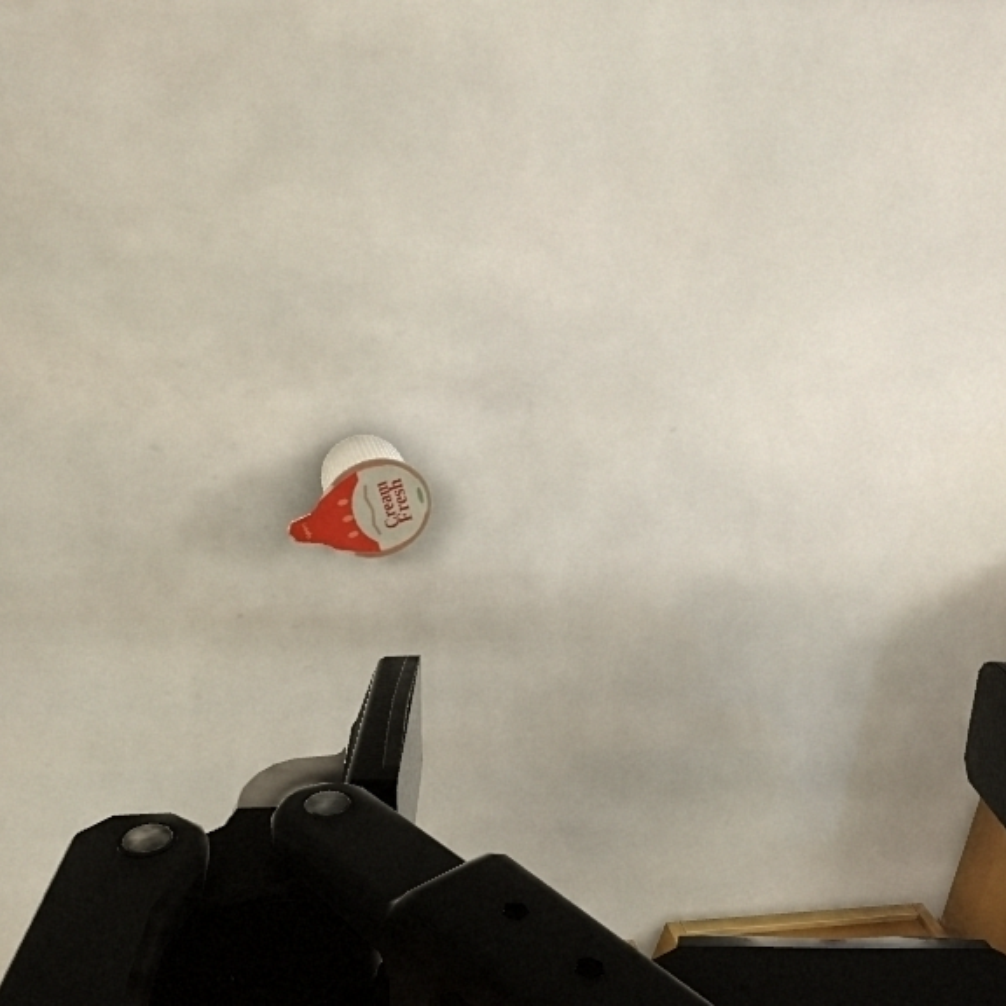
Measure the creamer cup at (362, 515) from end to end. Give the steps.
True size: about 3.6 cm
Opposite edges: (343, 551), (398, 452)
Size in the image = sqrt((398 - 343)^2 + (551 - 452)^2) = 113 px
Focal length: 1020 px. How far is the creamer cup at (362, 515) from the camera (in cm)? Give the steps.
Distance from the camera = focal length * true size / size in the image = 1020 * 3.6 / 113 = 32.5 cm
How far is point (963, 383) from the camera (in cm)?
40.7
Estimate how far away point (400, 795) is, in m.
0.12
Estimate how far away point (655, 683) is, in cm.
42.8
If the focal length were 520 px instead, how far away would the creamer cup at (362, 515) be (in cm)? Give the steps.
Distance from the camera = focal length * true size / size in the image = 520 * 3.6 / 113 = 16.6 cm
